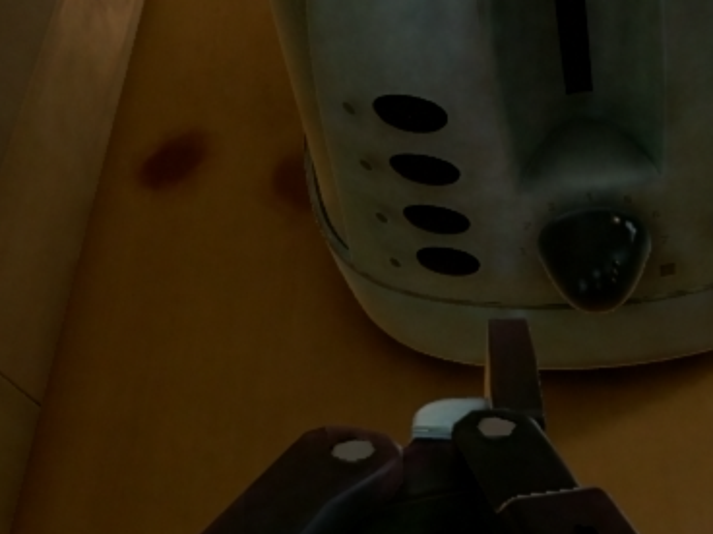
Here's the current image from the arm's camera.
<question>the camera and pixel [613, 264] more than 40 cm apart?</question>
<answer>no</answer>
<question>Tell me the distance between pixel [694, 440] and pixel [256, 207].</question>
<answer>17.0 cm</answer>
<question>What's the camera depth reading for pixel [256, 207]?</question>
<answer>34.4 cm</answer>
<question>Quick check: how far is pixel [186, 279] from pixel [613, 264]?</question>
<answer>17.0 cm</answer>
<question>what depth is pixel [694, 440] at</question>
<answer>24.9 cm</answer>
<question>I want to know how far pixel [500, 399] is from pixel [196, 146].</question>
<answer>25.7 cm</answer>
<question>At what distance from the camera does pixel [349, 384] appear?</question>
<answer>28.9 cm</answer>
